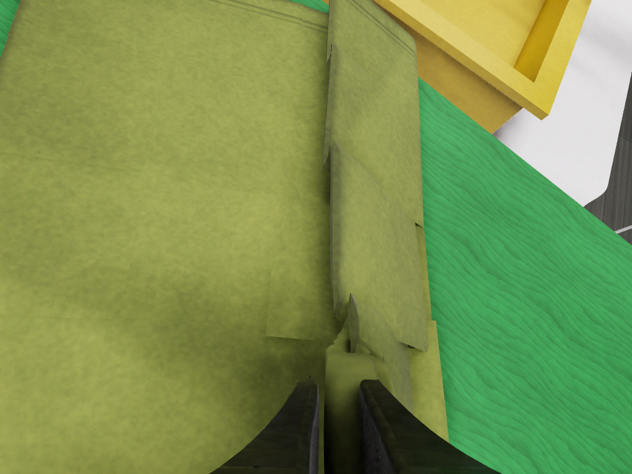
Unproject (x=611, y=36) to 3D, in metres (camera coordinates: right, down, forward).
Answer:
(0.382, -0.259, 0.511)

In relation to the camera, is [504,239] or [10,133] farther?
[504,239]

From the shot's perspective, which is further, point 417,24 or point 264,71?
point 417,24

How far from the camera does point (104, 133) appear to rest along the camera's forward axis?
195mm

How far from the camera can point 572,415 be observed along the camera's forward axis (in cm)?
22.1

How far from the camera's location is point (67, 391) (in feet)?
0.51

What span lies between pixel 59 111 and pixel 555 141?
433 millimetres

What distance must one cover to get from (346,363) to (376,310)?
4.6 centimetres

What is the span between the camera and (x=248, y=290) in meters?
0.19

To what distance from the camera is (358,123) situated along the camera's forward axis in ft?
0.68

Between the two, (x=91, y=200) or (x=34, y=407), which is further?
(x=91, y=200)

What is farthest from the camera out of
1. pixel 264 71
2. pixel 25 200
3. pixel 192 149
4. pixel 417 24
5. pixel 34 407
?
pixel 417 24

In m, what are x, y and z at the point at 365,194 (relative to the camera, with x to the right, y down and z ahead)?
(0.023, -0.020, 0.186)

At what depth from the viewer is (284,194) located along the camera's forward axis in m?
0.21

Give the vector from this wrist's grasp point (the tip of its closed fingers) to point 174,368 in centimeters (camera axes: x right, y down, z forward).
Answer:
(-6.7, 0.5, 5.0)

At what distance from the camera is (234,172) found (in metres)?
0.21

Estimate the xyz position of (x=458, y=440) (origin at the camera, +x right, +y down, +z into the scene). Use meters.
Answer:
(0.071, 0.102, 0.198)

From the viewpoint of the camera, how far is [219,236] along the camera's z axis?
0.19 meters

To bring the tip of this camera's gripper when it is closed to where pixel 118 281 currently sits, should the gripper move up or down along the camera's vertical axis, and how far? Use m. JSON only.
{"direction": "up", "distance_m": 0.032}

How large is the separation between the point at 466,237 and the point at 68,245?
0.694 ft

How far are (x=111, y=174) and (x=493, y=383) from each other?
0.22 m

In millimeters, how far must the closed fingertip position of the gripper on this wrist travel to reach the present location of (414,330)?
79

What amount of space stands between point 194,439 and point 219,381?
0.93 inches

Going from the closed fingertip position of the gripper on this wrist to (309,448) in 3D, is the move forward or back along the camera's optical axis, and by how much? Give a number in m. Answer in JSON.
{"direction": "back", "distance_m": 0.040}

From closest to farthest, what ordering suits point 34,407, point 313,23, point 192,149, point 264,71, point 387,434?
point 387,434
point 34,407
point 192,149
point 264,71
point 313,23

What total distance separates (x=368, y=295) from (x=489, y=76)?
0.25m

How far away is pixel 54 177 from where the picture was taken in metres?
0.18
